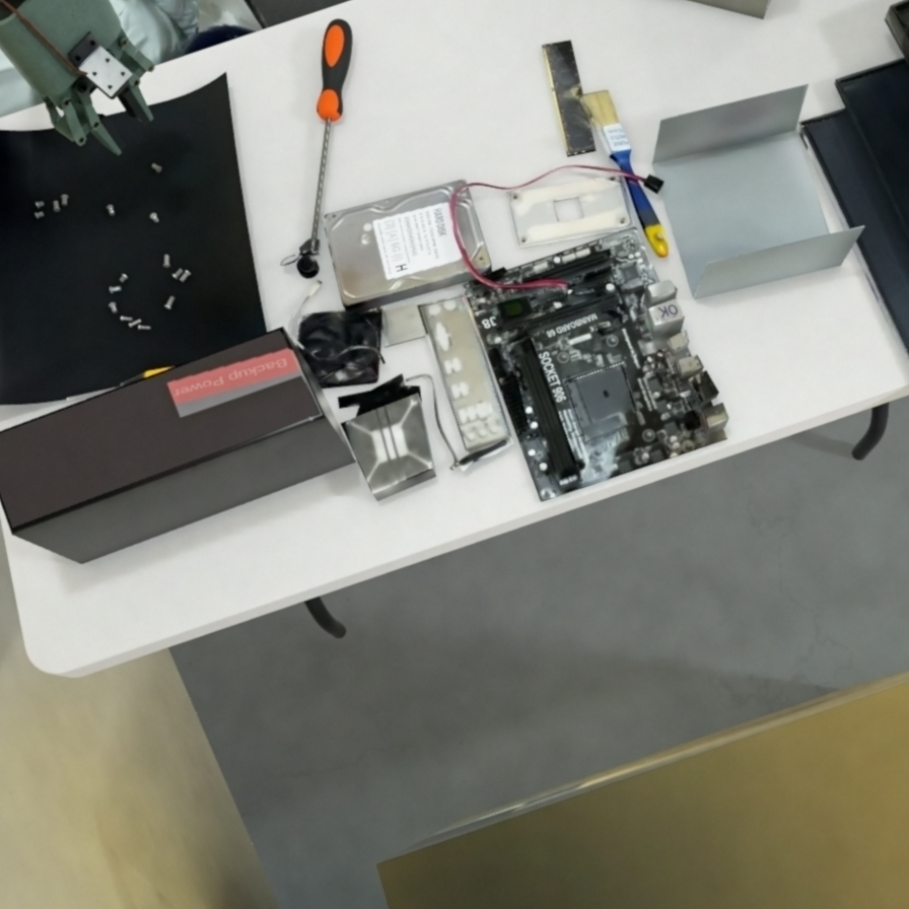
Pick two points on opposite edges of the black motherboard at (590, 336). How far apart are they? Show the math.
Real span ≈ 22.8 cm
Edges: (559, 251), (638, 469)
Apparent span = sqrt((638 - 559)^2 + (469 - 251)^2) = 232 px
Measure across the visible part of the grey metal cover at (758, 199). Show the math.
Real span ≈ 16.8 cm
Edges: (735, 101), (778, 279)
Apparent span = sqrt((778 - 735)^2 + (279 - 101)^2) = 183 px
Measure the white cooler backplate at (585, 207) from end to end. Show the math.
Real span ≈ 11.4 cm
Edges: (513, 220), (628, 200)
Apparent span = sqrt((628 - 513)^2 + (220 - 200)^2) = 117 px
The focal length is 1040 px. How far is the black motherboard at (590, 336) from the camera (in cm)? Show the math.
Distance from the camera = focal length * real span / apparent span = 1040 * 22.8 / 232 = 102.2 cm
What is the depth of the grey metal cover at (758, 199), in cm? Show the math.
Distance from the camera = focal length * real span / apparent span = 1040 * 16.8 / 183 = 95.5 cm
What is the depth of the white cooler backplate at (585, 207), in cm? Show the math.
Distance from the camera = focal length * real span / apparent span = 1040 * 11.4 / 117 = 101.3 cm
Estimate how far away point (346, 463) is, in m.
0.958
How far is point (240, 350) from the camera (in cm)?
86.2
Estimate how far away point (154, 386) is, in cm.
86.0
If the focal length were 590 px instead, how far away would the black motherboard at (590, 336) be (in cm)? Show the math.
Distance from the camera = focal length * real span / apparent span = 590 * 22.8 / 232 = 58.0 cm
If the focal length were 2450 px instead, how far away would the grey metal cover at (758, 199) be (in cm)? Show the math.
Distance from the camera = focal length * real span / apparent span = 2450 * 16.8 / 183 = 224.9 cm
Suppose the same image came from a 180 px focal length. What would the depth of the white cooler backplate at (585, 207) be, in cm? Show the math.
Distance from the camera = focal length * real span / apparent span = 180 * 11.4 / 117 = 17.5 cm
